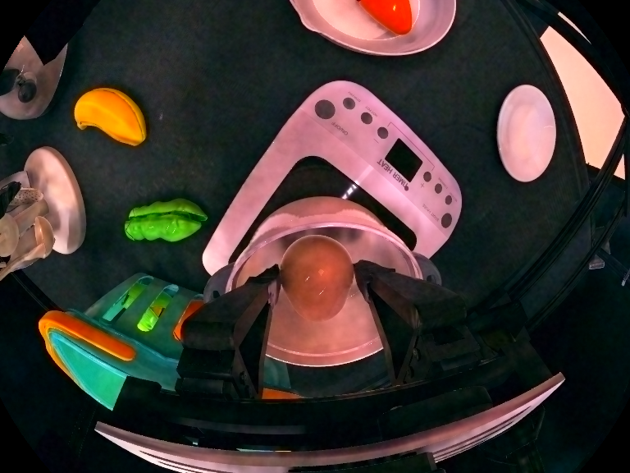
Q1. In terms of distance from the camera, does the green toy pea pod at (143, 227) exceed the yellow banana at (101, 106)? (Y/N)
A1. Y

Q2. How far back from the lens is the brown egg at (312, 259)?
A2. 4.9 inches

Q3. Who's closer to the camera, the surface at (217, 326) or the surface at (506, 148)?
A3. the surface at (217, 326)

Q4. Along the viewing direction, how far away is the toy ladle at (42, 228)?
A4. 5.3 inches

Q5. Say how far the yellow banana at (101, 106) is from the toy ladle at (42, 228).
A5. 5.9 inches

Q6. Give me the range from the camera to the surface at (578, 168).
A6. 7.2 inches

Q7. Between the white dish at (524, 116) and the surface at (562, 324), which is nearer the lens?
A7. the white dish at (524, 116)

